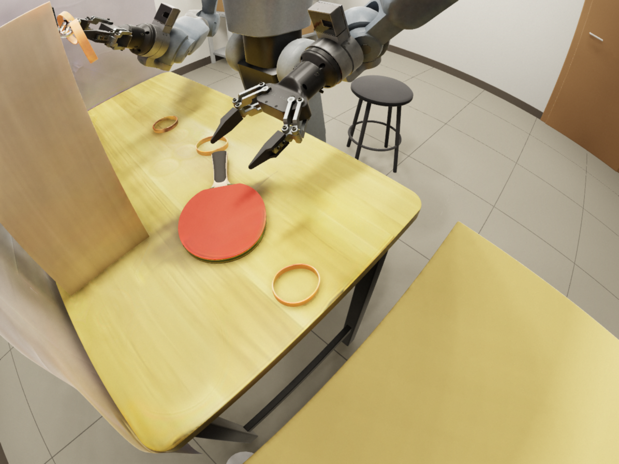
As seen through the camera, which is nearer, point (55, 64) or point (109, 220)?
point (55, 64)

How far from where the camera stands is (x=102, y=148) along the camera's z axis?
0.347m

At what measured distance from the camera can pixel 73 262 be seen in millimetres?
395

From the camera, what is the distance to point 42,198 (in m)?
0.307

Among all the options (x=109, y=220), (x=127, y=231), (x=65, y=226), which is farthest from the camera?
(x=127, y=231)

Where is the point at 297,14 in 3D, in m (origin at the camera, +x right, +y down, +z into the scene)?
(-0.028, -0.506, 0.617)

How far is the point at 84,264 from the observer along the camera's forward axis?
0.415 m

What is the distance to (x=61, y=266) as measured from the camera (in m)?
0.379

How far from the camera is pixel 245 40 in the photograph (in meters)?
0.688

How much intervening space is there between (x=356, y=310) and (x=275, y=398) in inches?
13.95

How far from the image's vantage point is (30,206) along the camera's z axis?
0.297 meters

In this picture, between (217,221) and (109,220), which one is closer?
(109,220)

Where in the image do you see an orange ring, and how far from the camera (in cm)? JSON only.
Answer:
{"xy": [300, 265], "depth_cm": 45.8}

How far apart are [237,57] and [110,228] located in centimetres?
59.0

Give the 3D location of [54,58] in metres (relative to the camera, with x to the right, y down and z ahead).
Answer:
(-0.280, -0.191, 0.231)

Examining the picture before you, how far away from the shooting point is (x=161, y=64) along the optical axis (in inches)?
23.98

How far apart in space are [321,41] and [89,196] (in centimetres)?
39.6

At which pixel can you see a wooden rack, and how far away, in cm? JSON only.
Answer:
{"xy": [51, 177], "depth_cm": 30.6}

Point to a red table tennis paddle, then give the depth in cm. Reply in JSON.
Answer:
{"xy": [213, 217], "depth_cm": 50.8}

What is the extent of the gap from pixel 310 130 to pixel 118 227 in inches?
24.56
